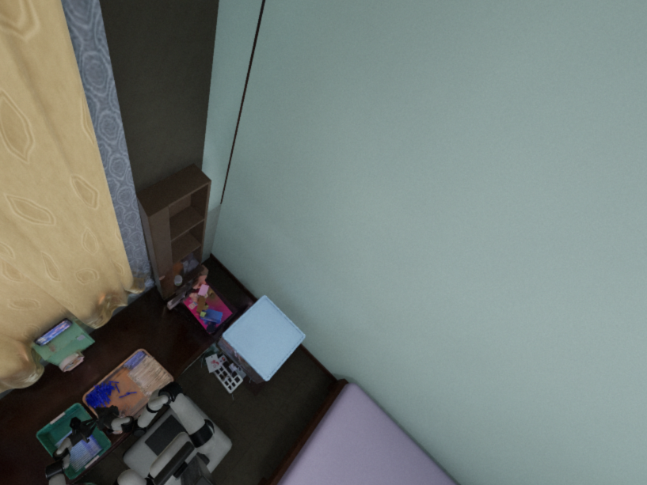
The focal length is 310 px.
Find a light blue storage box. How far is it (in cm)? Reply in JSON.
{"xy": [249, 339], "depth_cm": 201.5}
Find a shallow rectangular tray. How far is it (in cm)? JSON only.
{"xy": [135, 409], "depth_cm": 177.1}
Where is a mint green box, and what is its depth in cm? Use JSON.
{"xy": [66, 342], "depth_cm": 159.4}
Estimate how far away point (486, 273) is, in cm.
111.5
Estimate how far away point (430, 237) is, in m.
1.177
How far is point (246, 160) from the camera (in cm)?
160.6
